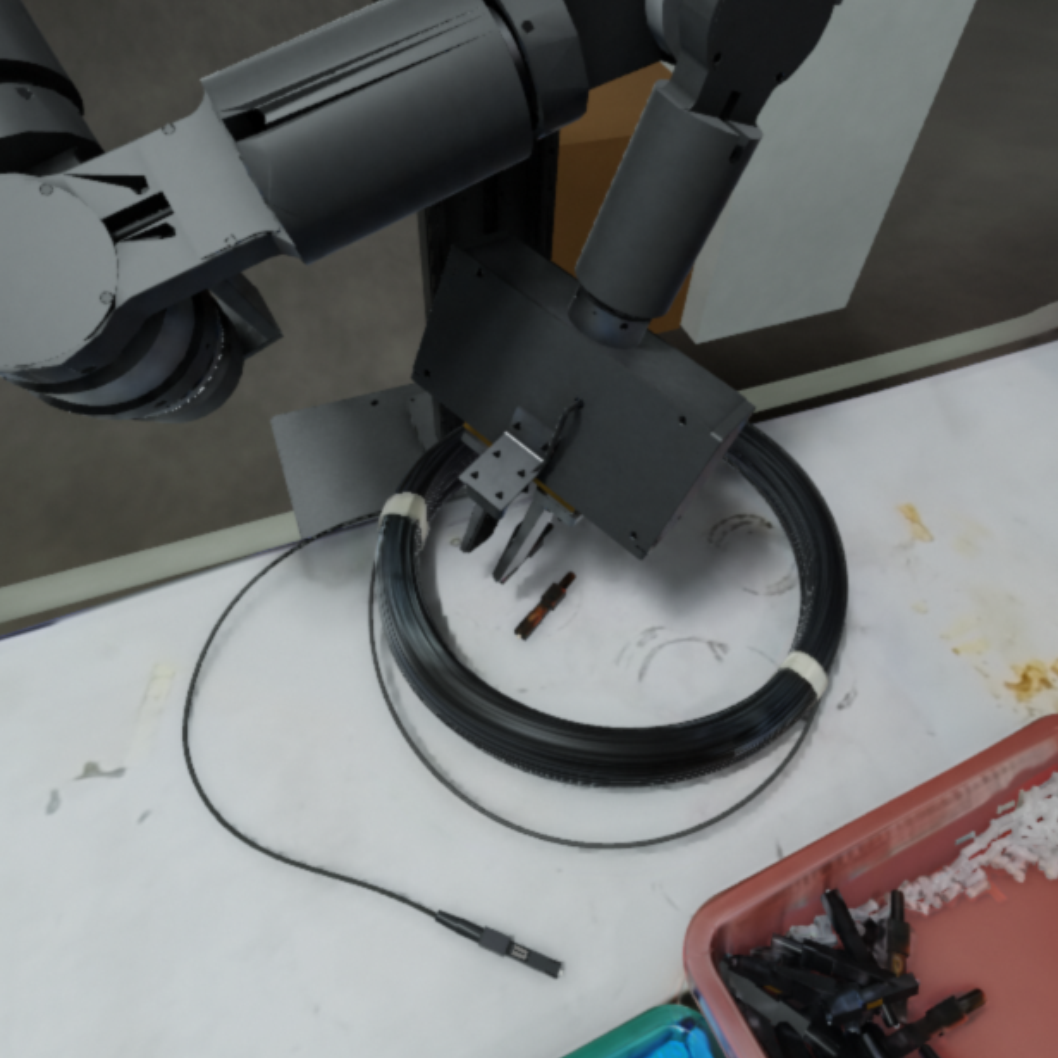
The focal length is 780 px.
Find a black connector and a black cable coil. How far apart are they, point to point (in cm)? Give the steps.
Black connector: pixel (513, 950), depth ≈ 36.1 cm
Black cable coil: pixel (694, 759), depth ≈ 39.8 cm
Gap in the image plane ≈ 11.6 cm
Depth gap = 39.8 − 36.1 = 3.7 cm
Distance = √(gap in the image plane² + depth gap²) = √(11.6² + 3.7²) = 12.2 cm
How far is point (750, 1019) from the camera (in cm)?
33.2
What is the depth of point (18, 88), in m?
0.29
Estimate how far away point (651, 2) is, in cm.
28.7
